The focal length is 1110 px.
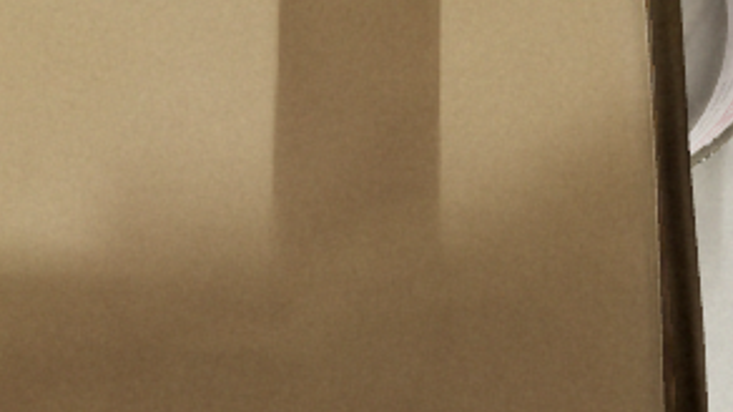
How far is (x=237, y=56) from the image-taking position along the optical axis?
99mm

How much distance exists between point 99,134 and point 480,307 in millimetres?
37

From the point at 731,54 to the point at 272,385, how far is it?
15.9cm

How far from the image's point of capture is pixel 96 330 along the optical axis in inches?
3.67

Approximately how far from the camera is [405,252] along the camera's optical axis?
99mm

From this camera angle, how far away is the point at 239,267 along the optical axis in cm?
9.7

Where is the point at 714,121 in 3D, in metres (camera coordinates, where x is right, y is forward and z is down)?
(0.064, 0.216, -0.015)

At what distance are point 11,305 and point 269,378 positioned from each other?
0.023 m

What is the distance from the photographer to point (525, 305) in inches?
3.97

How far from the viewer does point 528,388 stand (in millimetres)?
100

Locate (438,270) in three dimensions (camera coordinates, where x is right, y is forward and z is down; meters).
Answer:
(0.006, 0.100, 0.006)

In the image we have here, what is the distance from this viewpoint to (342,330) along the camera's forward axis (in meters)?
0.098

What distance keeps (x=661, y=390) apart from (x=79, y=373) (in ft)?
0.169

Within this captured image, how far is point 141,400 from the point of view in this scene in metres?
0.093

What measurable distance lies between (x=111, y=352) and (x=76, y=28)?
2.9cm

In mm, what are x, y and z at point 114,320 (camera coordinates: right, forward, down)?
(-22, 94, 10)

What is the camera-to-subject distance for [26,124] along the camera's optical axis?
95 millimetres

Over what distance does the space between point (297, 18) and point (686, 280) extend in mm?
42
